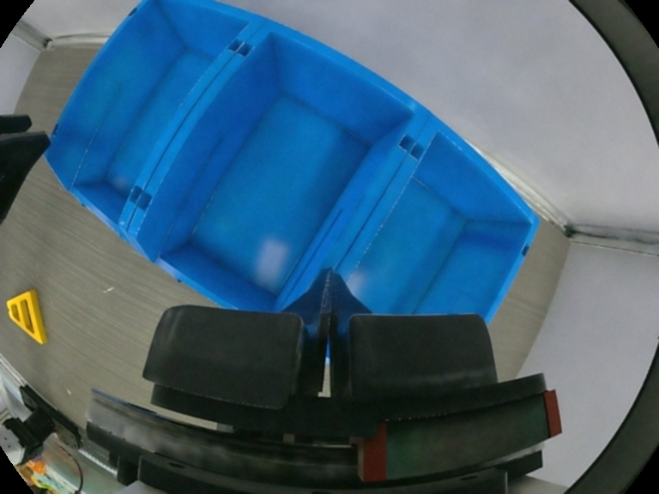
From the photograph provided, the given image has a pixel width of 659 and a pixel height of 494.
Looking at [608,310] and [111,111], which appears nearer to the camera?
[111,111]

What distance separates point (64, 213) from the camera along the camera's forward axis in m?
0.24

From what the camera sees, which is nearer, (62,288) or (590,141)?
(590,141)

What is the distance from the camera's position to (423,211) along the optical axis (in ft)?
0.98

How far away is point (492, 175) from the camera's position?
7.40 inches

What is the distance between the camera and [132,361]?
281 mm

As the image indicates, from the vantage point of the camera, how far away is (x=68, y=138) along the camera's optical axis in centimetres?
15.6

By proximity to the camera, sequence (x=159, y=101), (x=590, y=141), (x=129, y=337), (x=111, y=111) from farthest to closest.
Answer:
1. (x=129, y=337)
2. (x=159, y=101)
3. (x=111, y=111)
4. (x=590, y=141)

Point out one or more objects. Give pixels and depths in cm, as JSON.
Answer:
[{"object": "yellow wedge shaped block", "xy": [41, 334], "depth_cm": 24.4}, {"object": "blue bin", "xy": [129, 67], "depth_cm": 17.9}]

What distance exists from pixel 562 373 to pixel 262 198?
1.853 feet

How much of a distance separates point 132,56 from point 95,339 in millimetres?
381

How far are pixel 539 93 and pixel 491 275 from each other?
185 millimetres

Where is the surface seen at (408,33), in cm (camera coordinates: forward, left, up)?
(17.7, -7.1, 19.2)

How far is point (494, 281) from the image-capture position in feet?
0.70

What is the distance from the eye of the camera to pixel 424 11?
0.14 metres

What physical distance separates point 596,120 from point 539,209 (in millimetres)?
254

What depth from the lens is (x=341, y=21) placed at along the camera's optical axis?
188 millimetres

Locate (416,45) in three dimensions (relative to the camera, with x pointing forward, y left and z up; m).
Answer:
(0.188, -0.081, 0.189)
